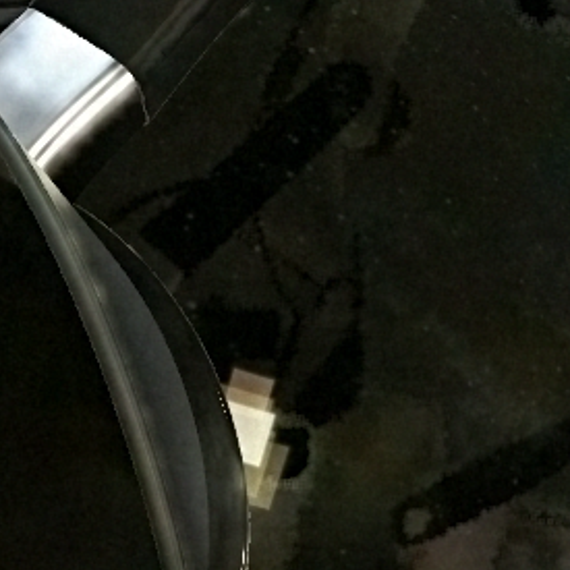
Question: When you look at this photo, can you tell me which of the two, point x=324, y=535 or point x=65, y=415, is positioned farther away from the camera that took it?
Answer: point x=324, y=535

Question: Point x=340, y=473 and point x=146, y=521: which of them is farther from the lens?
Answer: point x=340, y=473

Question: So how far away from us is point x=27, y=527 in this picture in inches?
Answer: ~4.4 inches

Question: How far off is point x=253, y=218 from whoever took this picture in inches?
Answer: ~6.1 inches

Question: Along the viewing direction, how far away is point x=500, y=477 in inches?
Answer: ~6.0 inches

